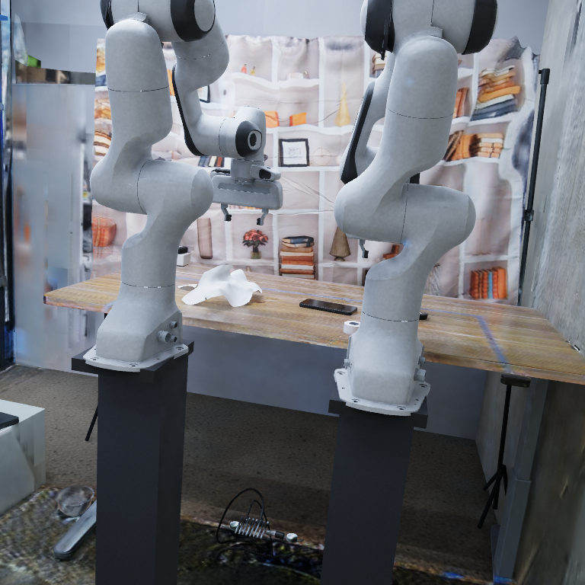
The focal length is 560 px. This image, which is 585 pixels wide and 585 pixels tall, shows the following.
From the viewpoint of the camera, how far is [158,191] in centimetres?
106.2

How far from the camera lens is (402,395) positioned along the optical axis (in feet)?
3.21

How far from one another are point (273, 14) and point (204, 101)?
89.0 centimetres

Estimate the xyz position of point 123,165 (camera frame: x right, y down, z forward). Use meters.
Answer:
(-0.319, -0.240, 1.061)

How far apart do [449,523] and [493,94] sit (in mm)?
1599

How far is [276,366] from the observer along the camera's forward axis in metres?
3.02

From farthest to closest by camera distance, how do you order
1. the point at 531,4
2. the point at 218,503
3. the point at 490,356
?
1. the point at 531,4
2. the point at 218,503
3. the point at 490,356

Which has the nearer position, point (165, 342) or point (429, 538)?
point (165, 342)

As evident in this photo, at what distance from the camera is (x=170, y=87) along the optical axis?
2.11 metres

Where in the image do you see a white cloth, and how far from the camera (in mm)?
[240, 295], 1704 mm

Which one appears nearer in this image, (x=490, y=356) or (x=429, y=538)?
(x=490, y=356)

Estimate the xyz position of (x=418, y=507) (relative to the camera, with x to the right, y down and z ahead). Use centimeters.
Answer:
(50.6, 86.3, 224.9)

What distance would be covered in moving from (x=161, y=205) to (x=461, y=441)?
2.31m

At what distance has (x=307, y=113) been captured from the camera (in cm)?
205.8

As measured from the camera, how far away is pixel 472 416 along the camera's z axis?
9.382 feet

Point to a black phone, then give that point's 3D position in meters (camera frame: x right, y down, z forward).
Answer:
(328, 305), at (0.112, 0.039, 1.730)

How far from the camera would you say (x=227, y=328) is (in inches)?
58.58

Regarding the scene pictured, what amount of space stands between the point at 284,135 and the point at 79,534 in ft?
5.11

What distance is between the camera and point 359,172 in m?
1.24
